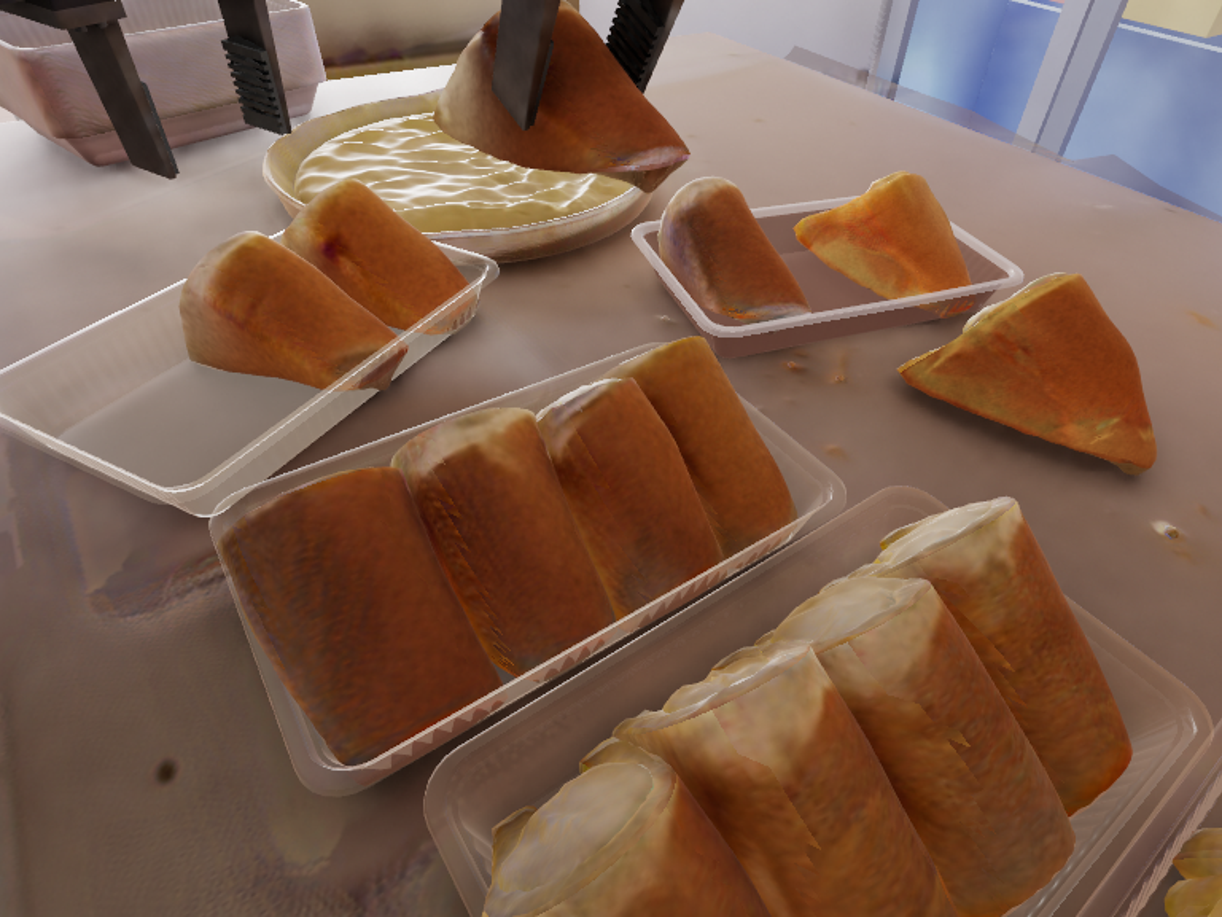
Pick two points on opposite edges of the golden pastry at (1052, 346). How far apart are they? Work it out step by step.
Real span ≈ 7.8 cm
Endpoints: (1020, 431), (1081, 274)
Span in pixels = sqrt((1081 - 1020)^2 + (431 - 274)^2) = 168 px
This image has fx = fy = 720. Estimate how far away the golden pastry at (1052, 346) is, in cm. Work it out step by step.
Distance from the camera = focal length * real span / span in pixels = 720 * 7.8 / 168 = 33.4 cm
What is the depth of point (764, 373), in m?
0.39
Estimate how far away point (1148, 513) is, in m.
0.33
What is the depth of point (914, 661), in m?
0.19
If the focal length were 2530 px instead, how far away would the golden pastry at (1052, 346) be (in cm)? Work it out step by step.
Distance from the camera = focal length * real span / span in pixels = 2530 * 7.8 / 168 = 117.5 cm
